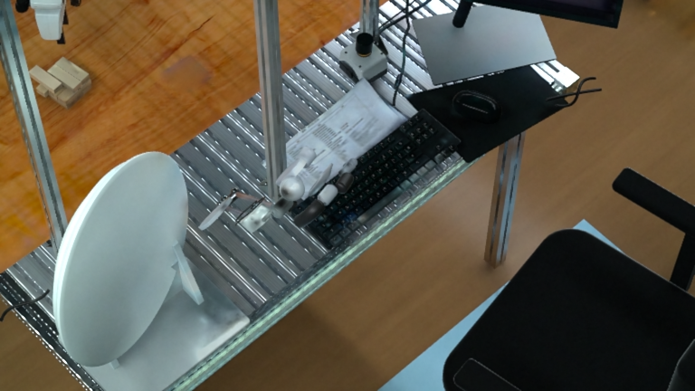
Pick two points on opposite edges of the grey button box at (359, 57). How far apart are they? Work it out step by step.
Actual span: about 9.1 cm
Edges: (351, 44), (374, 80)
Span in pixels = sqrt((374 - 351)^2 + (80 - 44)^2) = 43 px
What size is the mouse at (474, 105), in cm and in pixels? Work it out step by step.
Actual span: about 10.5 cm
Edges: (453, 98), (501, 114)
Span in pixels = sqrt((501 - 453)^2 + (114 - 98)^2) = 51 px
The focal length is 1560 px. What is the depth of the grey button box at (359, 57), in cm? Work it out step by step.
Depth = focal length * actual span / span in pixels = 1560 * 9.1 / 43 = 330.1 cm
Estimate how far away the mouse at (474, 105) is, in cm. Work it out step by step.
Depth = focal length * actual span / span in pixels = 1560 * 10.5 / 51 = 321.2 cm
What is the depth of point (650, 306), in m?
3.241
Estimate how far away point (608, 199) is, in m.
3.987
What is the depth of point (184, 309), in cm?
294.7
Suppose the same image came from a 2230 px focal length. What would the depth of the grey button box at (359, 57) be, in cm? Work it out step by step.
Depth = focal length * actual span / span in pixels = 2230 * 9.1 / 43 = 471.9 cm
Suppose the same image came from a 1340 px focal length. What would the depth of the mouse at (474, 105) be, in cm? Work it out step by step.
Depth = focal length * actual span / span in pixels = 1340 * 10.5 / 51 = 275.9 cm
